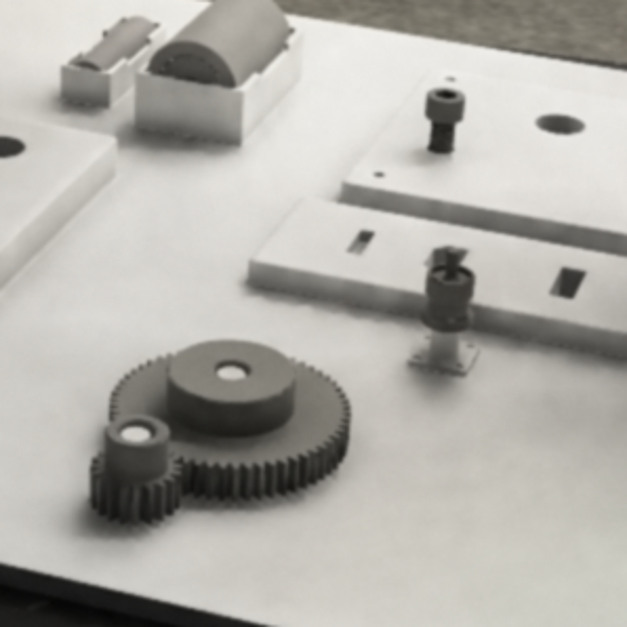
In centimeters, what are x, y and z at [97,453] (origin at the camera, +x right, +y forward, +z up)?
(-5.6, 57.5, -3.6)

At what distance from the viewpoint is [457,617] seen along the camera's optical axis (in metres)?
0.519

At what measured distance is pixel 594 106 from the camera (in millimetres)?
782

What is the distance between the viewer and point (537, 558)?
54.3 cm

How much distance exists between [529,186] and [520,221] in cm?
2.3

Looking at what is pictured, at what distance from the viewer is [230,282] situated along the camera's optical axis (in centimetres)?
66.4

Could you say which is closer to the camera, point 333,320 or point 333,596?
point 333,596

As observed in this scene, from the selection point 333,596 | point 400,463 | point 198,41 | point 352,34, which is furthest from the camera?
point 352,34

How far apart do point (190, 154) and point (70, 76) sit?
0.060 metres

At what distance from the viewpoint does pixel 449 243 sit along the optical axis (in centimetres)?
67.8

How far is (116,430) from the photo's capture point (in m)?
0.546

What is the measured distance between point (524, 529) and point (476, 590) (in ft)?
0.101

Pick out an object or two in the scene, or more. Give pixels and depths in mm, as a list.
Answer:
- large grey gear (310, 438): 568 mm
- thick grey cylinder (215, 47): 746 mm
- small grey gear (152, 489): 542 mm
- small stepped cylinder (445, 304): 615 mm

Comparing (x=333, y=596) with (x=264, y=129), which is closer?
(x=333, y=596)

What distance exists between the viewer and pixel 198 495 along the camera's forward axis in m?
0.558

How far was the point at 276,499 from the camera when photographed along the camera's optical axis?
560 mm

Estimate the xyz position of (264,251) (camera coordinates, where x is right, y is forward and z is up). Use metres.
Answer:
(-0.015, 0.665, 0.019)

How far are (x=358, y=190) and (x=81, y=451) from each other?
0.567 ft
